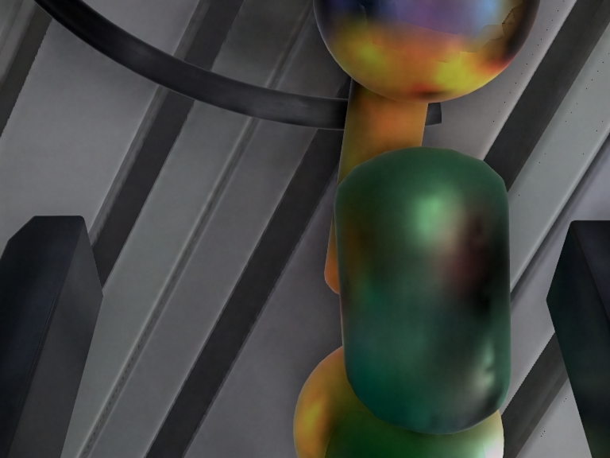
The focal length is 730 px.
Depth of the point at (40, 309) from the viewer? Around 0.087 m.
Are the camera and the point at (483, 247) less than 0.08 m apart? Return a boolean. False
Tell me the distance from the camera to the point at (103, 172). About 0.138 m.
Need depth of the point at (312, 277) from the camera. About 0.142 m from the camera.
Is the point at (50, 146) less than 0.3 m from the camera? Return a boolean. True
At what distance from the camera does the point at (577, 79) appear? 0.133 m, roughly.
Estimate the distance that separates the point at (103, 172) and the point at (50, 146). Somewhere around 0.011 m.
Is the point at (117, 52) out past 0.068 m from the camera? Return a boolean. True
